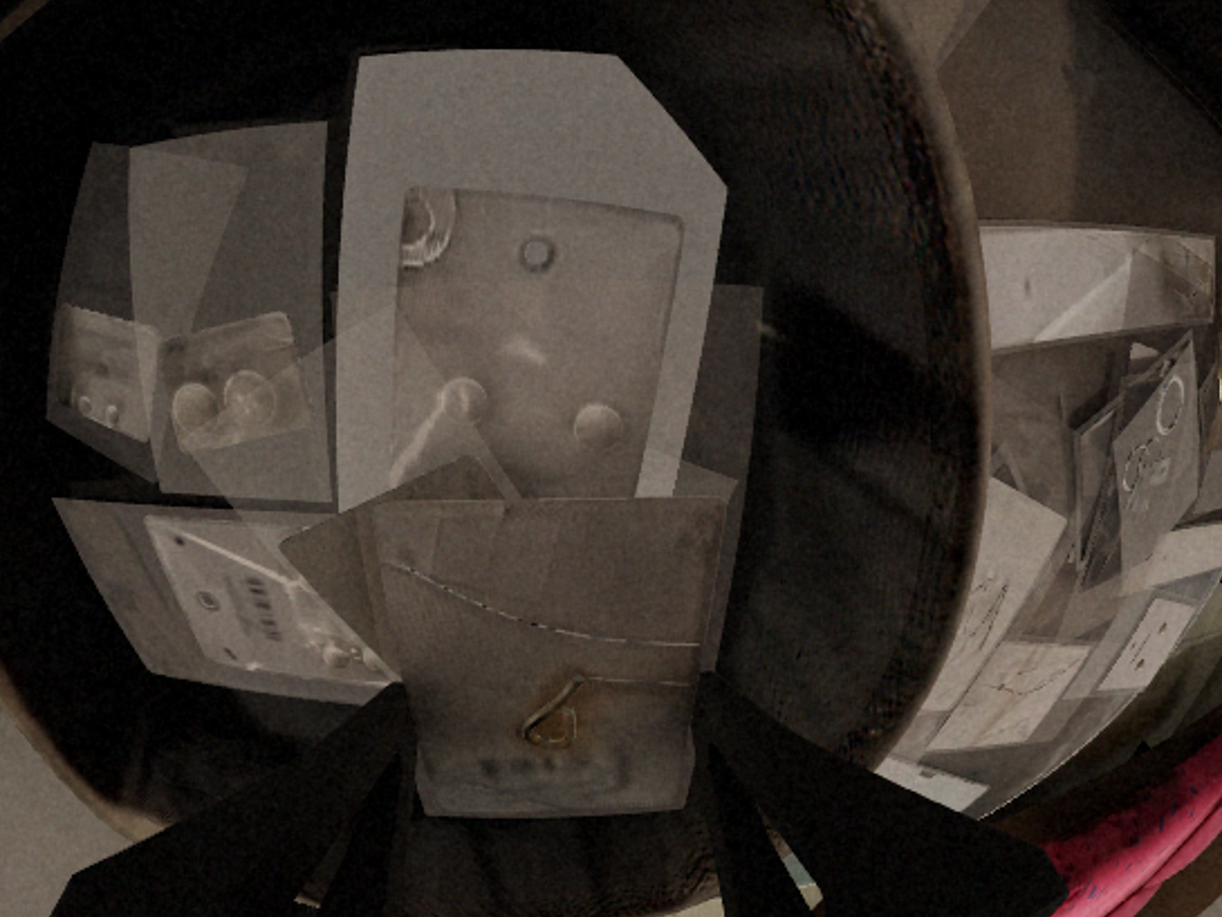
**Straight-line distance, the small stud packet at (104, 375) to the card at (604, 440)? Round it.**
about 13 centimetres

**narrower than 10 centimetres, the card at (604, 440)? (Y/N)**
Y

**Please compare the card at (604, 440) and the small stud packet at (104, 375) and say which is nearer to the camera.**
the card

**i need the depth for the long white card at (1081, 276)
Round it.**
about 11 centimetres

